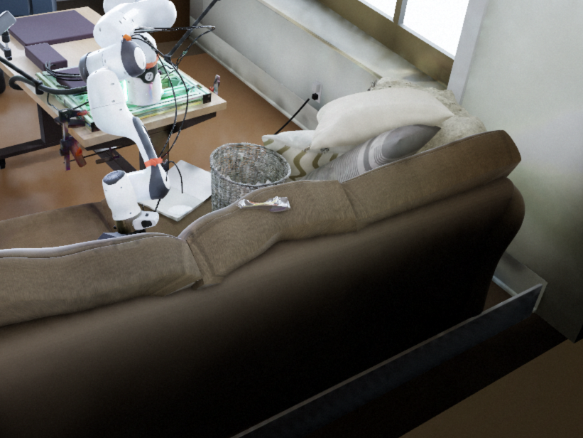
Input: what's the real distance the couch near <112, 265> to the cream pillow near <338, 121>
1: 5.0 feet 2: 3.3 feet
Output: 2
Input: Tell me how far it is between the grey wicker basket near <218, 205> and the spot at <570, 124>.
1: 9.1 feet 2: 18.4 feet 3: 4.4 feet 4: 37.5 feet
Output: 3
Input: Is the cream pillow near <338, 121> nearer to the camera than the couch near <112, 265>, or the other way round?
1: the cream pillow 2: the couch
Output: 2
